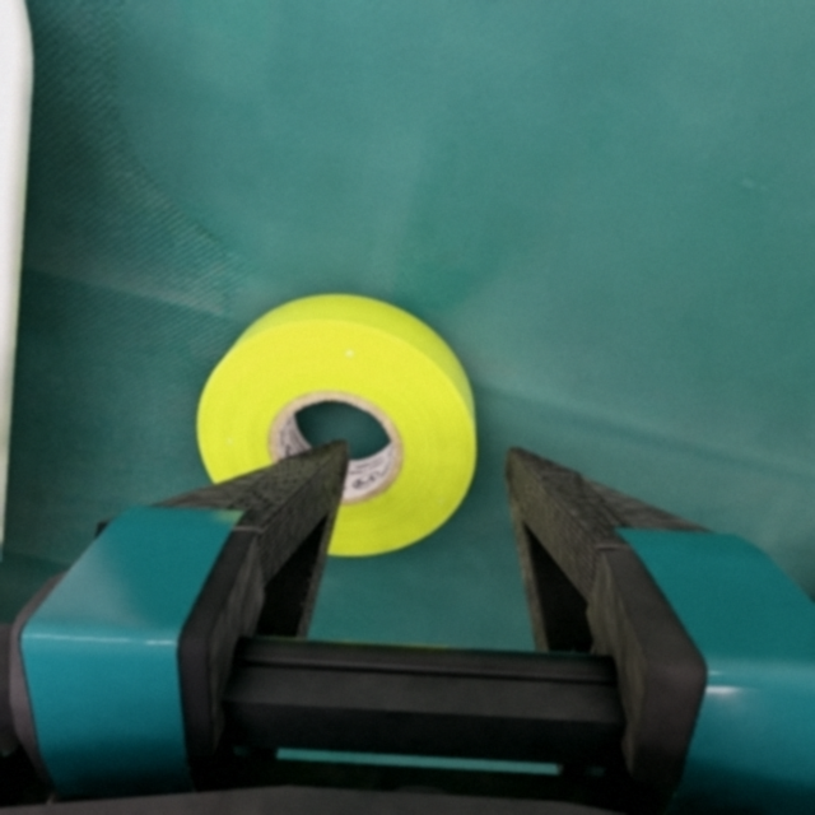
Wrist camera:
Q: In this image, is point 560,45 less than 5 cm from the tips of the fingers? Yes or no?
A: no
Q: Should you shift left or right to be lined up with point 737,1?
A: Pretty sure it's right.
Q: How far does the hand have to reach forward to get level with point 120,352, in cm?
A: Around 2.5 cm to go.
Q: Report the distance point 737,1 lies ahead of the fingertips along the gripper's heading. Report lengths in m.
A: Point 737,1: 0.022 m.
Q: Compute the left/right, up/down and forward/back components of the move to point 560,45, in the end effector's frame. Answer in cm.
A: The hand-frame displacement from the fingertips to point 560,45 is 2.7 cm to the right, 9.4 cm up and 2.3 cm forward.
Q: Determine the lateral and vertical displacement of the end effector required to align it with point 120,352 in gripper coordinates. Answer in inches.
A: You'd move 3.5 in to the left and 0.7 in up.
